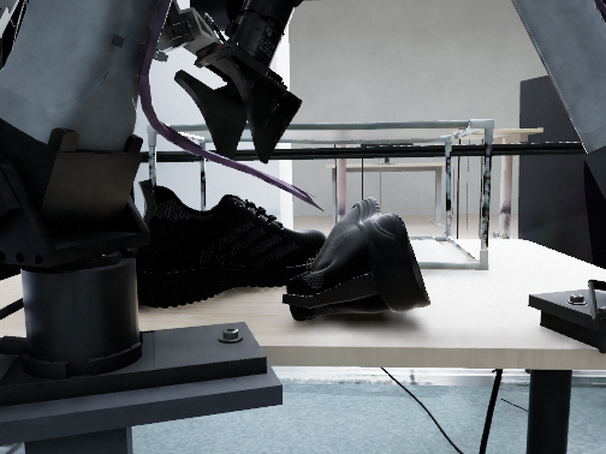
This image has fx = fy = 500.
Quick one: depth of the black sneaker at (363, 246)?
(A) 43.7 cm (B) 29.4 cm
(A) 43.7 cm
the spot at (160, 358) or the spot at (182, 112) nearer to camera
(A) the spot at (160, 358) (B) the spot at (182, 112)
(A) the spot at (160, 358)
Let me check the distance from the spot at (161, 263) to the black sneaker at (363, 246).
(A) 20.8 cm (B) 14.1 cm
(A) 20.8 cm
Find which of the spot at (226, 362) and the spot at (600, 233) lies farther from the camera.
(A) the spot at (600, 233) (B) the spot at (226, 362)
(A) the spot at (600, 233)
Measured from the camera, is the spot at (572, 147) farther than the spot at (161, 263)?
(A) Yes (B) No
(A) Yes
